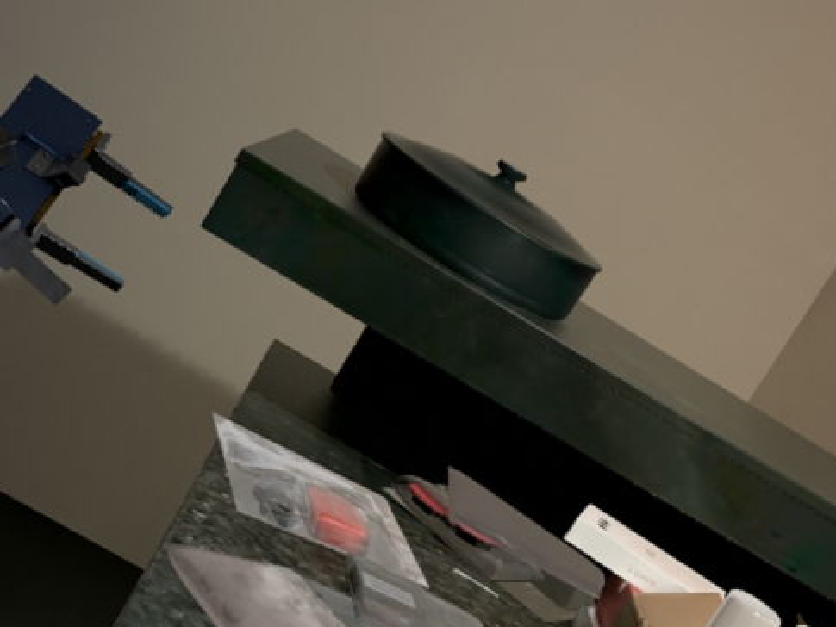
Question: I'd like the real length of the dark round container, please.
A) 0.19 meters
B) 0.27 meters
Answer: B)

